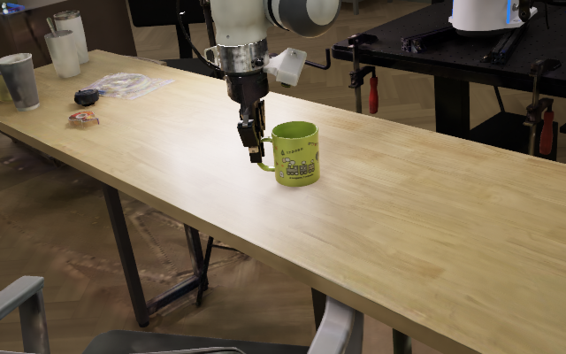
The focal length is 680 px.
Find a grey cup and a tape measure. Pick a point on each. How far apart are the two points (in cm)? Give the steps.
Grey cup: pixel (18, 72), depth ≈ 175.2 cm
Tape measure: pixel (86, 96), depth ≈ 176.6 cm
Difference across the image ≈ 18.3 cm
Depth difference = 176.6 - 175.2 = 1.4 cm
Distance = √(difference across the image² + depth difference²) = √(18.3² + 1.4²) = 18.4 cm
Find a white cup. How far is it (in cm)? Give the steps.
Position in the image: (66, 65)
Edge pixels: (58, 31), (67, 77)
Span in the image = √((67 - 58)² + (77 - 31)²) = 47 px
True span ≈ 14.8 cm
Depth = focal length × true span / span in the image = 680 × 14.8 / 47 = 214.1 cm
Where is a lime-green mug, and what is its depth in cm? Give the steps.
Position in the image: (288, 150)
Edge pixels: (288, 122), (288, 186)
Span in the image = 186 - 122 = 64 px
True span ≈ 12.3 cm
Depth = focal length × true span / span in the image = 680 × 12.3 / 64 = 130.7 cm
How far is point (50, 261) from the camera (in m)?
2.42
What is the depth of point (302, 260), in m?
1.02
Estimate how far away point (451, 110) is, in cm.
165.7
